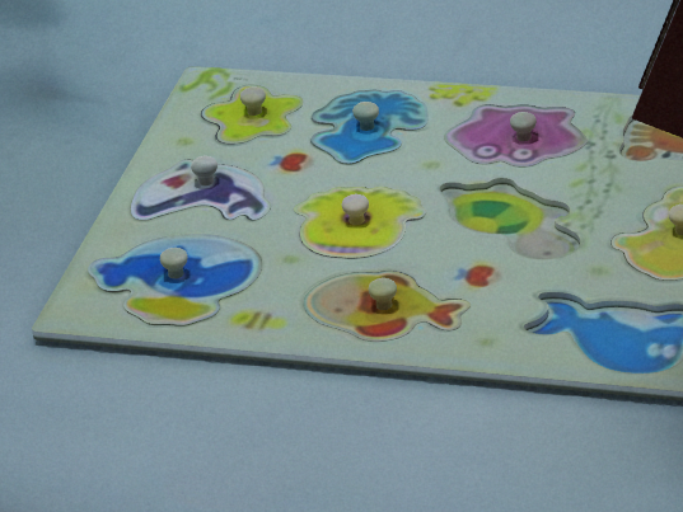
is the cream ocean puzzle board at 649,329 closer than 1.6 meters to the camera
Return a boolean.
true
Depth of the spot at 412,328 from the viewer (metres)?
1.23 meters
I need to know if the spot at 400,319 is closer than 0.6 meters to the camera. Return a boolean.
false
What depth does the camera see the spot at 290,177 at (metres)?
1.33 meters
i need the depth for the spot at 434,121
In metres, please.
1.36 meters
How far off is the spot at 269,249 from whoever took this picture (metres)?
1.29 meters
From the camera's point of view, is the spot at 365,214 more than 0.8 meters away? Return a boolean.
true
